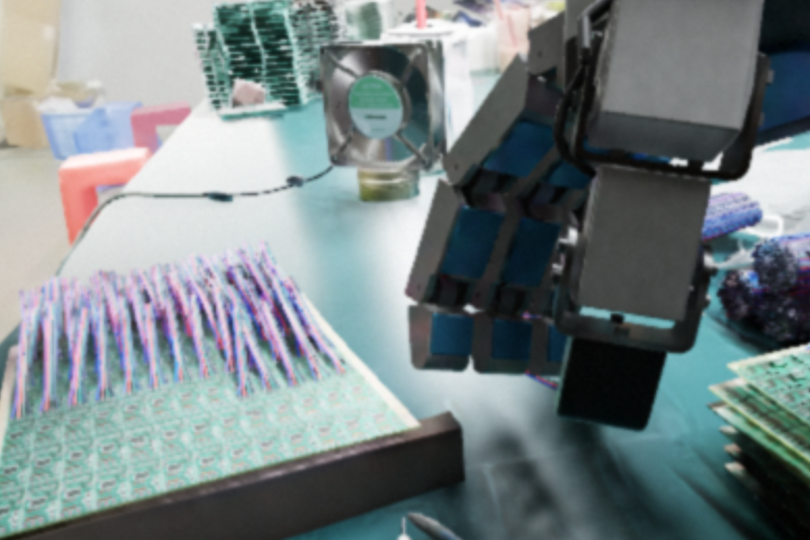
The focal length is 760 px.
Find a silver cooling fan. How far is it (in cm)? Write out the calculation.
Pixel: (370, 86)
Opposite edges: (381, 41), (385, 168)
Size in the image = sqrt((385 - 381)^2 + (168 - 41)^2) = 127 px
Physical size ≈ 12.2 cm
Distance from the camera = focal length * physical size / size in the image = 760 * 12.2 / 127 = 73.0 cm
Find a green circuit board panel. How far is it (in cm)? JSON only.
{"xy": [136, 424], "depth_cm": 32.8}
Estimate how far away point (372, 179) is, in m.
0.768
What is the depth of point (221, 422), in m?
0.324
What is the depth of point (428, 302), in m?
0.353
